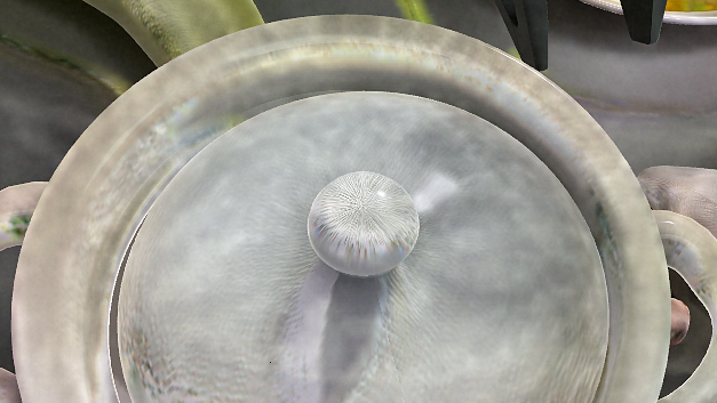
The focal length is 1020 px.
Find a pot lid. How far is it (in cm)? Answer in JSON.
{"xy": [488, 320], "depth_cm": 23.5}
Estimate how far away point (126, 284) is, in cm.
25.3
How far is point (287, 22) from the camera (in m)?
0.285
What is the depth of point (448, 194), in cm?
24.7
